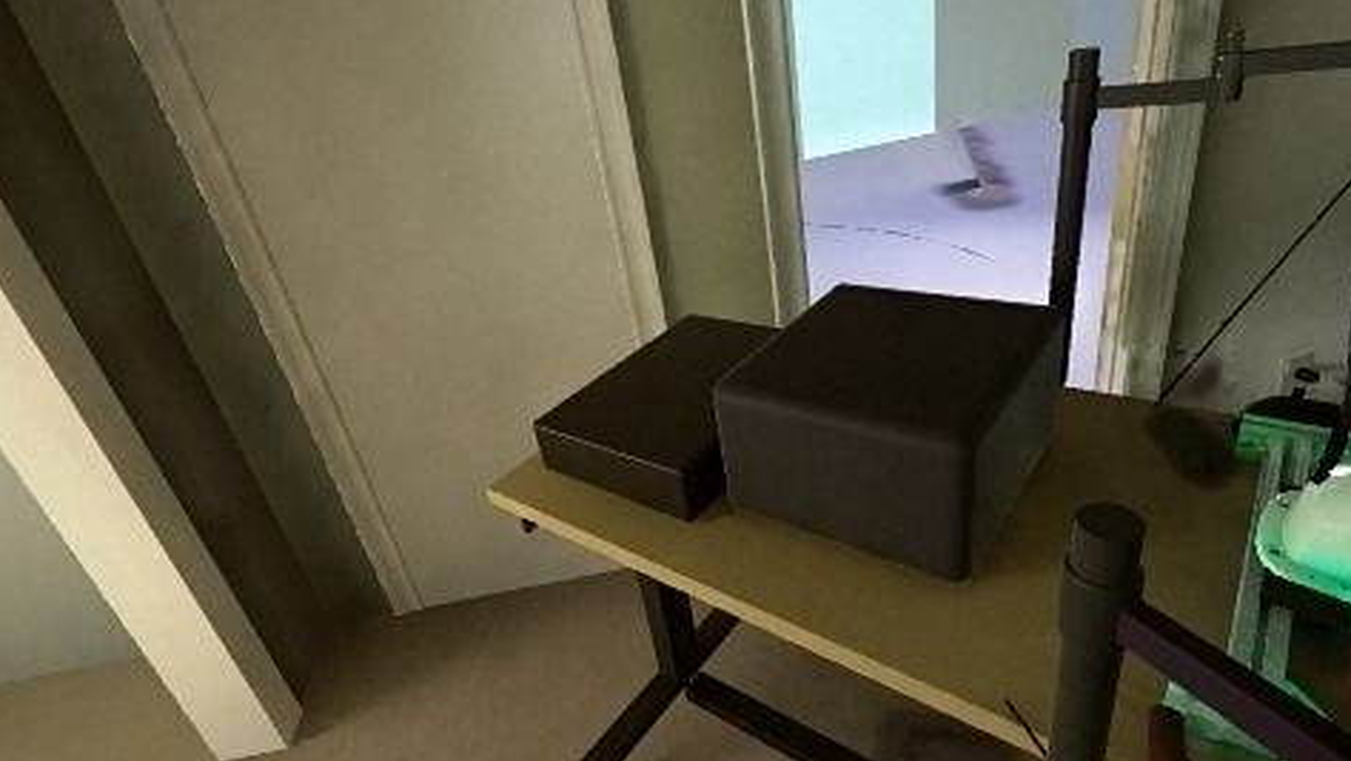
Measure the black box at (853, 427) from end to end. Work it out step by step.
Actual size ~ 41.4 cm
Edge pixels: (715, 413), (1042, 448)
Size in pixels = sqrt((1042 - 715)**2 + (448 - 413)**2) = 329 px
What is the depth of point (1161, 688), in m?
0.687
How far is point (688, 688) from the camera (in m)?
1.623
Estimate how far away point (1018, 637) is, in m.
0.763
